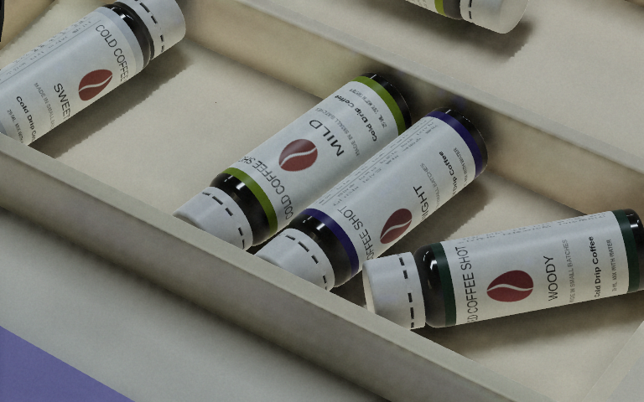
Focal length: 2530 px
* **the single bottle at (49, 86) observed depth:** 76.1 centimeters.
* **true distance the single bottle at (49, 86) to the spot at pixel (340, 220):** 10.8 centimeters.
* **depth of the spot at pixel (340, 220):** 71.1 centimeters.
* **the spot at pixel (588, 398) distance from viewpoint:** 65.9 centimeters.
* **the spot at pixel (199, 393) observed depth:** 70.4 centimeters.
